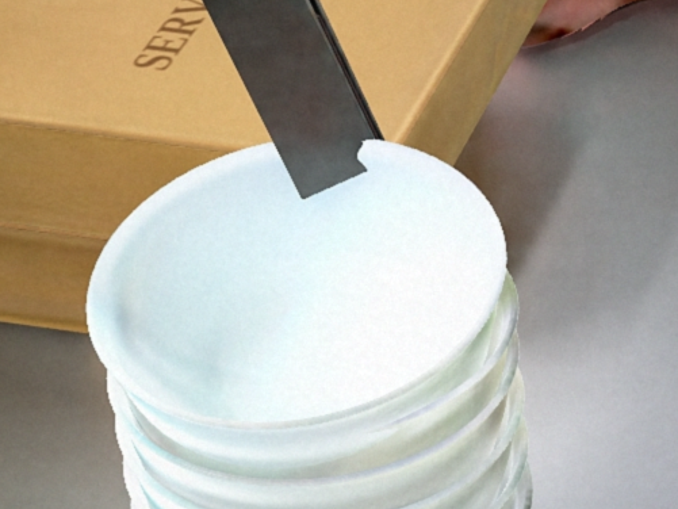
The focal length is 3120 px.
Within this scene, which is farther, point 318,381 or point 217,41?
point 217,41

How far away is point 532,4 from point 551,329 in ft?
0.453

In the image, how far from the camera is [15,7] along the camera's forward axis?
1044mm

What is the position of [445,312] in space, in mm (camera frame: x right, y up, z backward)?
(28, -15, -825)

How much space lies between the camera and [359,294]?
0.840m

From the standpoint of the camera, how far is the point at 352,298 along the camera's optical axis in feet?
2.752

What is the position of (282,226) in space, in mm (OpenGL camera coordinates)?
(-15, 8, -846)

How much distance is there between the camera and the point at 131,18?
3.394ft

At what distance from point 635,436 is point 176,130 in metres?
0.171

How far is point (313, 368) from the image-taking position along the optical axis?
2.694ft

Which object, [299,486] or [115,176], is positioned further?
[115,176]

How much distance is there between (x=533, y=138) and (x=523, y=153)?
11 mm

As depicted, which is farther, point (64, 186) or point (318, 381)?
point (64, 186)

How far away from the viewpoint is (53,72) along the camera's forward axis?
100.6 centimetres

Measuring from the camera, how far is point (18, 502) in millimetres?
950

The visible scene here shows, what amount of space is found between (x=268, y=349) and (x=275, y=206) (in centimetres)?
4.1

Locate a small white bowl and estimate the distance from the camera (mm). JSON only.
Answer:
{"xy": [348, 280], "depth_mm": 843}

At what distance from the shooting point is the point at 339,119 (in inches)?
32.69
